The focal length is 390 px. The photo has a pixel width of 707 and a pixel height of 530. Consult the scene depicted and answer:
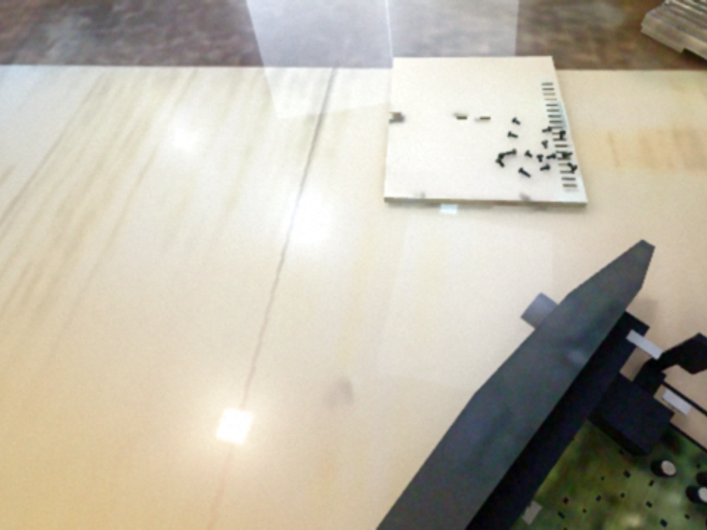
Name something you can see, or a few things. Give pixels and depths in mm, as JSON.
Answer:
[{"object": "white cover plate", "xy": [442, 174], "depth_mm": 297}]

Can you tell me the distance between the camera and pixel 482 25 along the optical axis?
0.394 meters

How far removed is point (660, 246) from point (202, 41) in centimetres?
47.3

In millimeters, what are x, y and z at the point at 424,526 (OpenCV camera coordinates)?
(28, 100, 149)

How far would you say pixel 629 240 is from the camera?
256 millimetres

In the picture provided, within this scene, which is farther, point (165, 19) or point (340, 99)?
point (165, 19)

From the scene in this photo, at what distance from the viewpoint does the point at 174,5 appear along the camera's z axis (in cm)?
48.1

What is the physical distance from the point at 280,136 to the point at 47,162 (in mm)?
208

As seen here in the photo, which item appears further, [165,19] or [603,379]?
[165,19]

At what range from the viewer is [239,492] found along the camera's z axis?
217 mm

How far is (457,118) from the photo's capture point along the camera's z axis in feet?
1.094

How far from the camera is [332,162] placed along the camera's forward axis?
32.6 centimetres

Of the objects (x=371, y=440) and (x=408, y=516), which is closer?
(x=408, y=516)

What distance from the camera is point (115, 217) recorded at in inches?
12.84

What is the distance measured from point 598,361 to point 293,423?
168 millimetres

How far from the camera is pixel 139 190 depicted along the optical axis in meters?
0.337

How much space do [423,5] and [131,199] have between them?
1.173 feet

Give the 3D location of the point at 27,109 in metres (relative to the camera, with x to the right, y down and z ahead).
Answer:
(-0.319, -0.153, 0.411)
